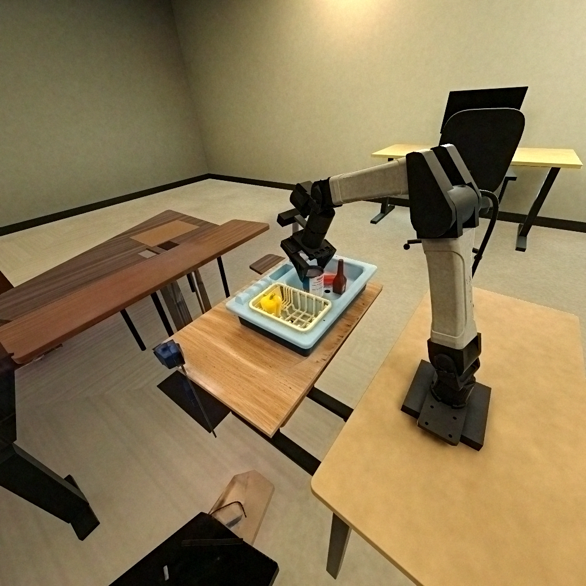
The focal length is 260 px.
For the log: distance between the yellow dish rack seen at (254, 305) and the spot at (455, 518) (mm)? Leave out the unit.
550
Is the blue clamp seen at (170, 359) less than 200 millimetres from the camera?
no
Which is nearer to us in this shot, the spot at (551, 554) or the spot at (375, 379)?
spot at (551, 554)
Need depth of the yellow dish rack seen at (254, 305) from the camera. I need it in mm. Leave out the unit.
690
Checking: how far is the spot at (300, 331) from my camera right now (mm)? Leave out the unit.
589
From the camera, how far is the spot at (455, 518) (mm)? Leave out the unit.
407
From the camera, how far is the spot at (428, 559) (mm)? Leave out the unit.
372
